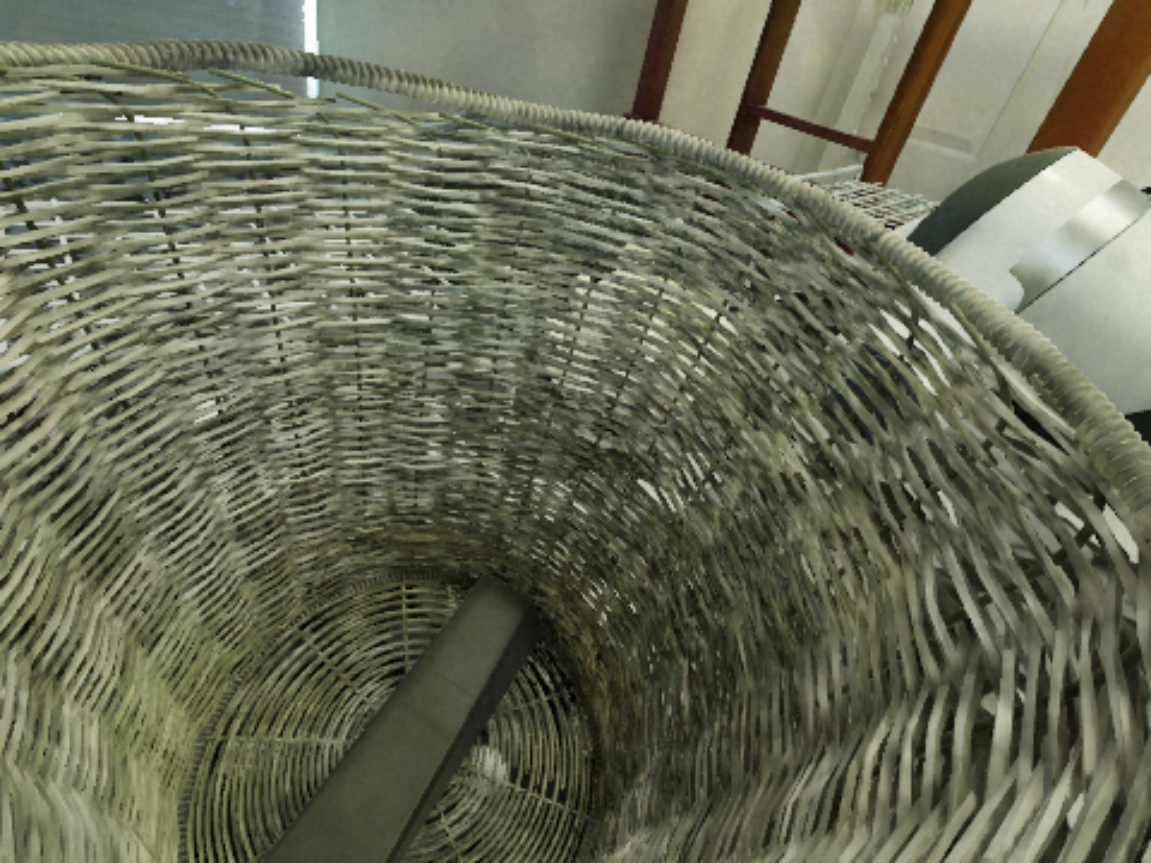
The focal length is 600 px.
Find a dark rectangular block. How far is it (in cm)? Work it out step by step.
Location: (387, 770)
Edges: (375, 714), (455, 775)
Size in pixels = √((455 − 375)² + (775 − 714)²) = 101 px
Real size ≈ 4.6 cm
Depth = focal length × real size / size in pixels = 600 × 4.6 / 101 = 27.3 cm
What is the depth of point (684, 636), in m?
0.249
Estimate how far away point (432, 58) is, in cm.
137.0
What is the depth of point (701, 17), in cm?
161.3
